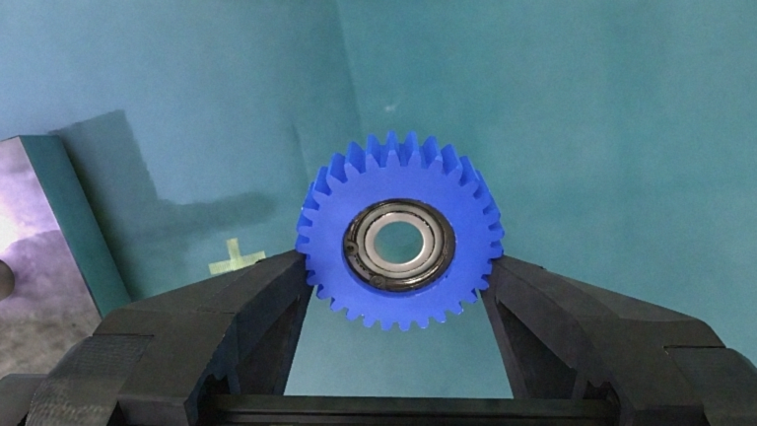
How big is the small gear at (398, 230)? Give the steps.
Actual span: about 6.0 cm
Opposite edges: (305, 262), (493, 198)
Span in pixels = sqrt((493 - 305)^2 + (262 - 198)^2) = 199 px
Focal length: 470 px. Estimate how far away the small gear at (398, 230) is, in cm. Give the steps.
Depth = focal length * actual span / span in pixels = 470 * 6.0 / 199 = 14.2 cm
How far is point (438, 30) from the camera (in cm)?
20.9
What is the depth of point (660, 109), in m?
0.220
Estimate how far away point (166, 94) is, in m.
0.208
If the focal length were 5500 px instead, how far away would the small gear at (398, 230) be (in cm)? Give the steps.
Depth = focal length * actual span / span in pixels = 5500 * 6.0 / 199 = 165.8 cm
